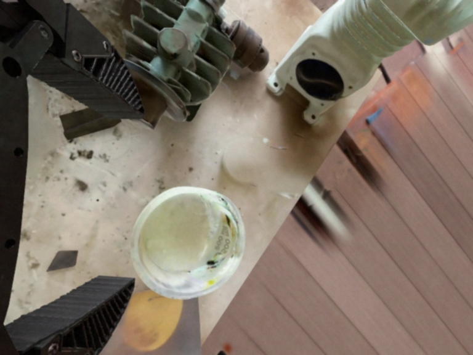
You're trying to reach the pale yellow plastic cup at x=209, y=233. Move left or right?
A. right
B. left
A

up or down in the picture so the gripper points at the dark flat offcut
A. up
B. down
B

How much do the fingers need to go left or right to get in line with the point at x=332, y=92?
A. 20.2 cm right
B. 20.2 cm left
A

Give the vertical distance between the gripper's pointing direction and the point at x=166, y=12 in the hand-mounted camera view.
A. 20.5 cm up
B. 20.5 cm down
A

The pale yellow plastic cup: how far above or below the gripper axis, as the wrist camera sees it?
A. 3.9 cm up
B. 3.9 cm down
B

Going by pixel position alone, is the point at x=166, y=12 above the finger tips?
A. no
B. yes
B

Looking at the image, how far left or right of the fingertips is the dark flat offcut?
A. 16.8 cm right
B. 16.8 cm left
B

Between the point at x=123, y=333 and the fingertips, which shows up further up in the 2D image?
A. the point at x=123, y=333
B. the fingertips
B

